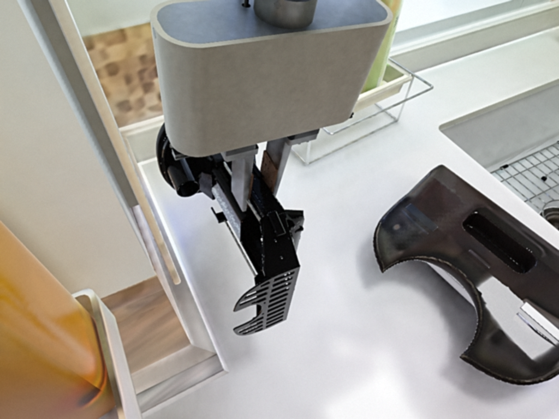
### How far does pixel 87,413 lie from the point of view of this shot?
In camera coordinates, pixel 87,413 has a depth of 21.5cm.

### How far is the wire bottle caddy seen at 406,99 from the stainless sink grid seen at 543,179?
The wire bottle caddy seen at 406,99 and the stainless sink grid seen at 543,179 are 59.9cm apart.

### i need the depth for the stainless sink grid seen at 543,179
From the lens, the stainless sink grid seen at 543,179 is about 94.5cm away.

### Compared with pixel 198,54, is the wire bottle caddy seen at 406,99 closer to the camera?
no

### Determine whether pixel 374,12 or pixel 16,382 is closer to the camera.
Comparing how far pixel 374,12 and pixel 16,382 are from the camera, the nearer is pixel 16,382.

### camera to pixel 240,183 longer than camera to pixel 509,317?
no

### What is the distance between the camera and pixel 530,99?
Seen from the camera, pixel 530,99 lies at a depth of 80.5cm.

